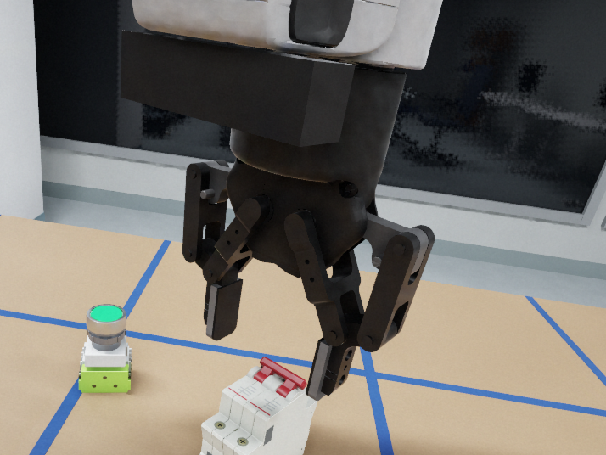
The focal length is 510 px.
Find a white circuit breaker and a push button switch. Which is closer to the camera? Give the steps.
White circuit breaker: pixel (270, 426), depth ≈ 29.8 cm
Push button switch: pixel (113, 349), depth ≈ 38.4 cm
Comparison: 29.8 < 38.4
Answer: white circuit breaker
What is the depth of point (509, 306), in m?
0.632
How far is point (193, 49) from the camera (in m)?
0.177
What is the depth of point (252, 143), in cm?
22.1
